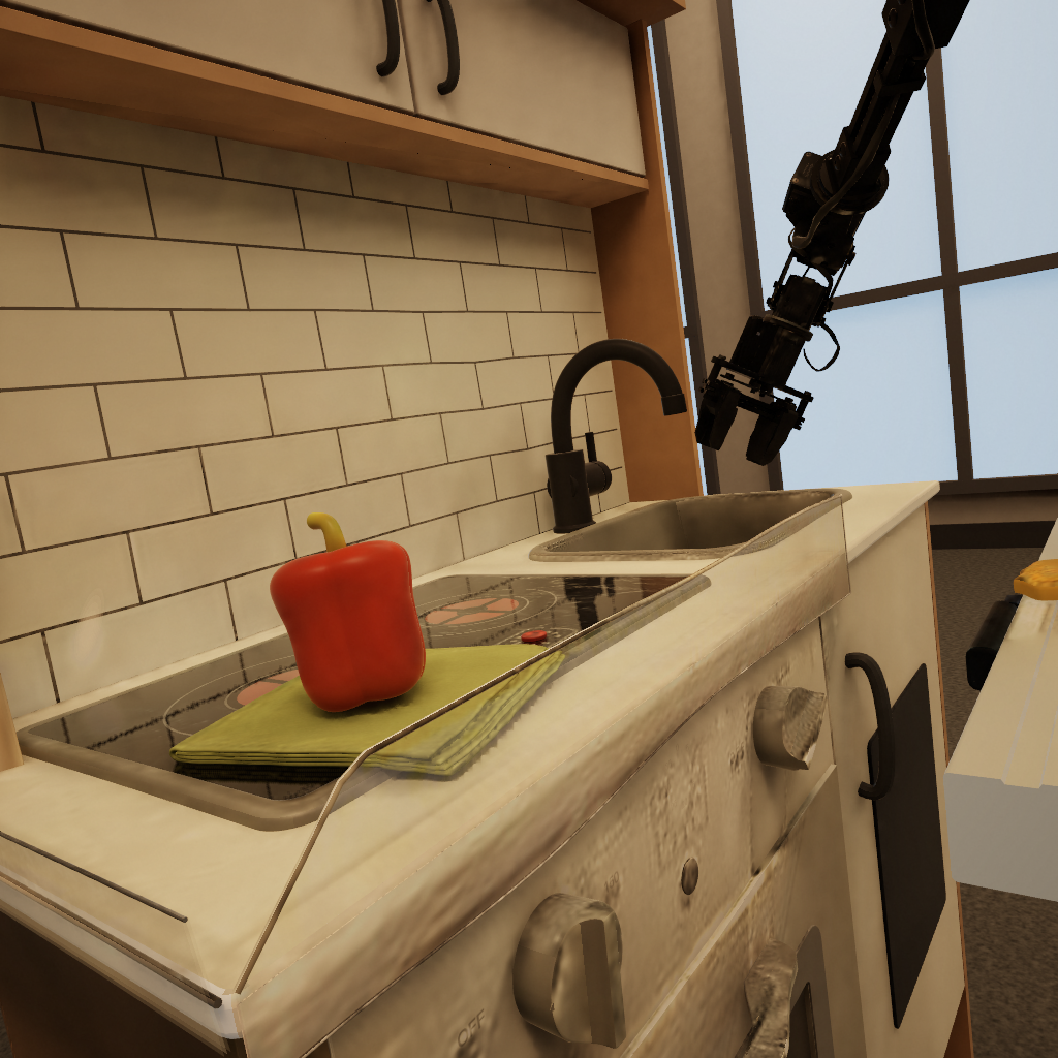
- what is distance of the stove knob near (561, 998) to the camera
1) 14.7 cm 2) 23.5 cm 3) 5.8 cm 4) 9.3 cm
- 2
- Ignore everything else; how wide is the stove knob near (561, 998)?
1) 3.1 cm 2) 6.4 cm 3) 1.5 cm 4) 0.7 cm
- 1
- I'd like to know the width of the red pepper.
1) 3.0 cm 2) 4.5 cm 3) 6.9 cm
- 2
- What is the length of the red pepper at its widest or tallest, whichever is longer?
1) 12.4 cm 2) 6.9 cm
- 2
